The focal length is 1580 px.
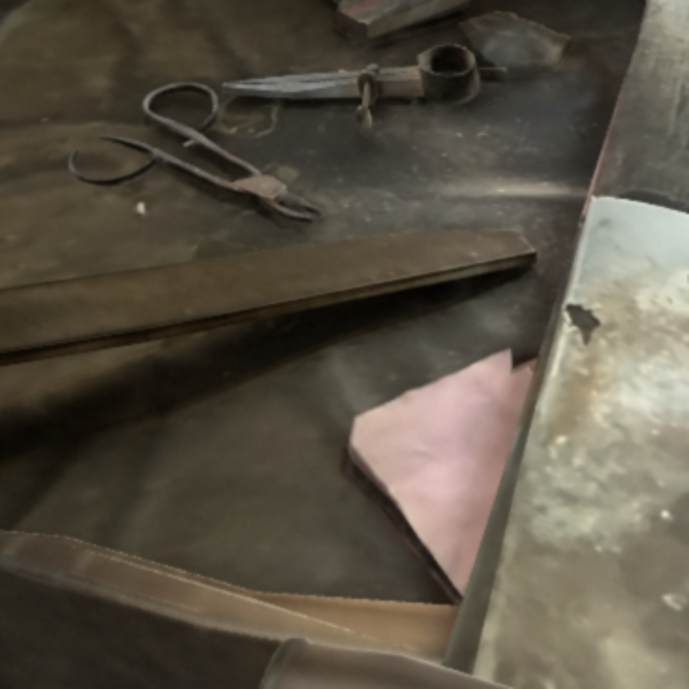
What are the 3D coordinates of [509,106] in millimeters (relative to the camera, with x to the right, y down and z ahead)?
(67, -97, 651)

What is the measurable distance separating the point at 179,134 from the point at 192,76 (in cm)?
4.5

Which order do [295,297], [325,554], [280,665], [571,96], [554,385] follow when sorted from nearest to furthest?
[280,665] → [554,385] → [325,554] → [295,297] → [571,96]

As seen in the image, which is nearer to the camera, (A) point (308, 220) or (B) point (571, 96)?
(A) point (308, 220)

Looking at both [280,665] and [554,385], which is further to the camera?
[554,385]

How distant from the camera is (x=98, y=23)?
0.716m

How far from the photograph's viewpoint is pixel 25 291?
1.666ft

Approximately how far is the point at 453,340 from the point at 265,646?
18.4cm

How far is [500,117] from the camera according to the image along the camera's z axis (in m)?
0.646

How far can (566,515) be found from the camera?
333 mm

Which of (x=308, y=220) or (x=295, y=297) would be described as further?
(x=308, y=220)

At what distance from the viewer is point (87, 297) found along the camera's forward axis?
0.510 m

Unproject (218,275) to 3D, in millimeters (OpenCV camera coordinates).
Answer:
(-42, -23, 528)

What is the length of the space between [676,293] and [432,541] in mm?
122

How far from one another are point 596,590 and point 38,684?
0.602 feet

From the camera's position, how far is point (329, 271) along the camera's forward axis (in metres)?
0.538

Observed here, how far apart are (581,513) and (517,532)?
0.016 meters

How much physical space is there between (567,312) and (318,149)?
278 mm

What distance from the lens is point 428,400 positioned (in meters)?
0.504

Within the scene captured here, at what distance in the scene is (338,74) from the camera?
66.0 centimetres

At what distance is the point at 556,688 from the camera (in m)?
0.299

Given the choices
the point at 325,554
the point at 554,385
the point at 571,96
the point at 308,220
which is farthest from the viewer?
the point at 571,96

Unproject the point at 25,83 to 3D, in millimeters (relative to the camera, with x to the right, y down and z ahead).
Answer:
(-136, -111, 685)
